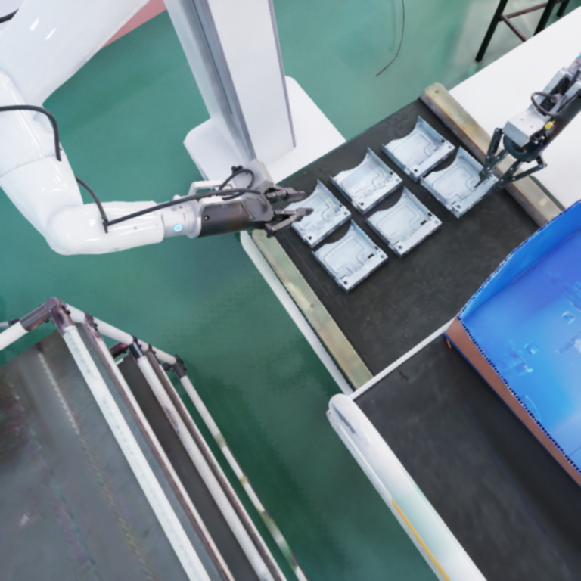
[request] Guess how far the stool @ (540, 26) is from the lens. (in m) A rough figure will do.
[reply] 1.71 m
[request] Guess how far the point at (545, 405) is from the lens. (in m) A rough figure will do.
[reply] 0.65 m
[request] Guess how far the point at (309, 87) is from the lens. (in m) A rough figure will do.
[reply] 2.10 m
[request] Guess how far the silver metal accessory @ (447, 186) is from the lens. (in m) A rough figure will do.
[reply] 0.98 m
